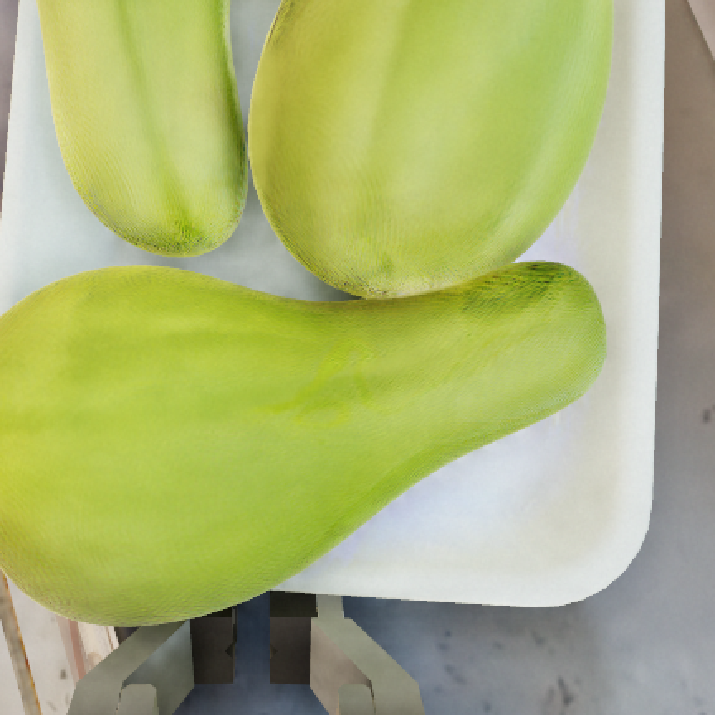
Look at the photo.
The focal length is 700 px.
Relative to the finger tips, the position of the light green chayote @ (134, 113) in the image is higher.
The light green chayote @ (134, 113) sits 0.100 m from the gripper's fingertips.
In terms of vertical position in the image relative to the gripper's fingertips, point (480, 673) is further down.
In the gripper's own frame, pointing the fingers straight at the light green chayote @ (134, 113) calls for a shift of 0.020 m left and 0.097 m up.
